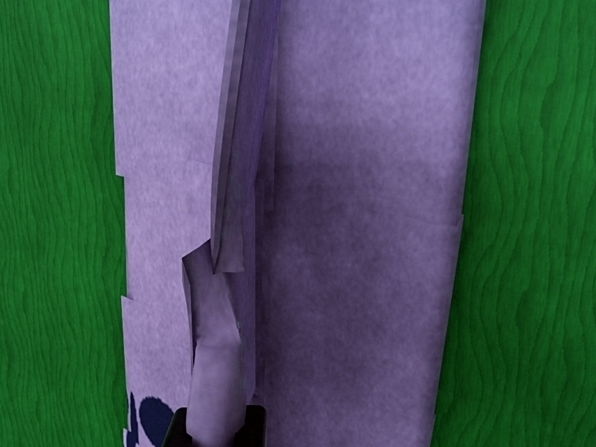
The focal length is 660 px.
- Would you say the point at (110, 197) sits under 40 centimetres away from the camera? Yes or no?
- Yes
- Determine whether the point at (488, 258) is located at a distance greater than 10 centimetres from the camera. Yes or no?
- Yes
- How far is the point at (460, 108) located from the point at (488, 258) (centimetres)?
- About 4.9 centimetres
- How far back from the lens is the point at (500, 74) (centimetres)?
- About 19.8 centimetres
- Compute the depth of the point at (520, 63) in camera coordinates. Give it in centimetres.
- About 19.4 centimetres
- How far is the point at (460, 108) from where the picture was taken (centimetres)?
- About 20.1 centimetres
- Estimate how far from the lens the point at (411, 299) is. Give it in centimetres.
- About 22.7 centimetres
- I'd like to know the distance between the point at (320, 173) and the point at (500, 74). Give it in centimetres.
- About 6.7 centimetres
